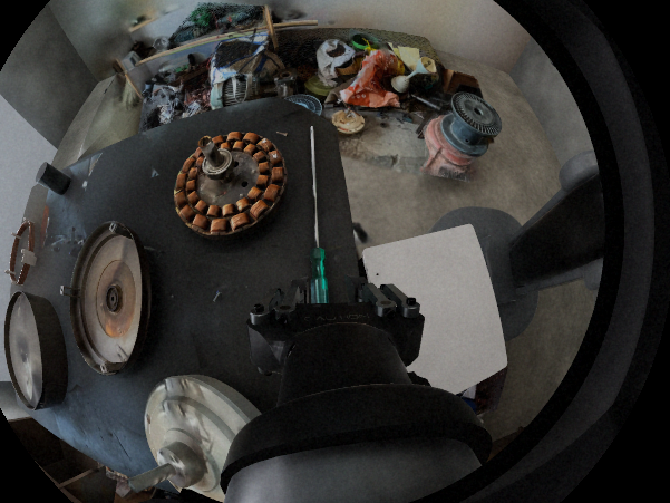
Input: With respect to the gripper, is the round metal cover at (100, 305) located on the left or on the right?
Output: left
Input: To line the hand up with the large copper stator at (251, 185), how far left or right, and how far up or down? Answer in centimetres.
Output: 8.4 left; 9.3 up
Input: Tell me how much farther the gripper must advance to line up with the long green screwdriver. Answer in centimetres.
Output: 3.9
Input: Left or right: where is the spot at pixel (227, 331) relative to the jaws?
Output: left
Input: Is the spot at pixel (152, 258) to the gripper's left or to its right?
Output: left
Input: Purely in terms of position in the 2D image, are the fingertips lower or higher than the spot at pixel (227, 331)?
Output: higher
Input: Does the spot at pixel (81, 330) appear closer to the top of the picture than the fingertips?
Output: no
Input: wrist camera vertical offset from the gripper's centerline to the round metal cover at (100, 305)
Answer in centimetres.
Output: 6.3 down
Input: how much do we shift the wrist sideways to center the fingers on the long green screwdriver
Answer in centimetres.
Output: 0.8 left
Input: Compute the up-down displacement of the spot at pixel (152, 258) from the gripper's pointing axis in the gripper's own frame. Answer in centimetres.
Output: 0.4 up
